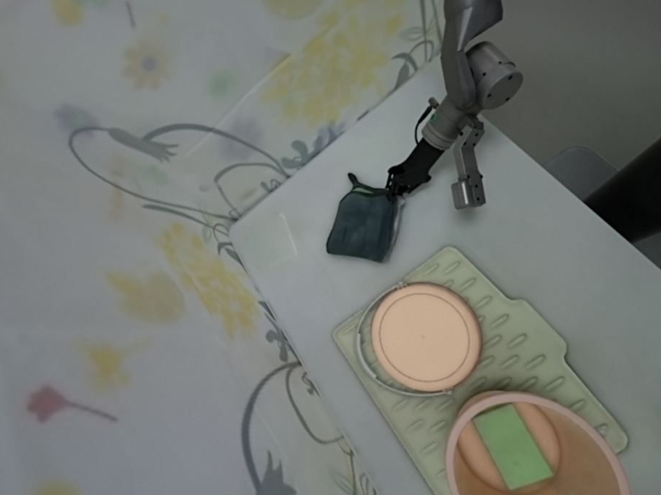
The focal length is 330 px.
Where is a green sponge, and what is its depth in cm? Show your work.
Position in the image: (502, 420)
Edges: (491, 457), (531, 435)
Apparent size = √((531 - 491)² + (457 - 435)²) = 46 px
Actual size ≈ 7.0 cm
Distance from the camera = focal length · actual size / apparent size = 330 · 7.0 / 46 = 50.2 cm
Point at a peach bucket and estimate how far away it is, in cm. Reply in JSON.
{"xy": [443, 355], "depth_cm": 46.3}
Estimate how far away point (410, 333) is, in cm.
48.3
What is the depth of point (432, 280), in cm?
63.9
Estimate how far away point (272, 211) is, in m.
0.794
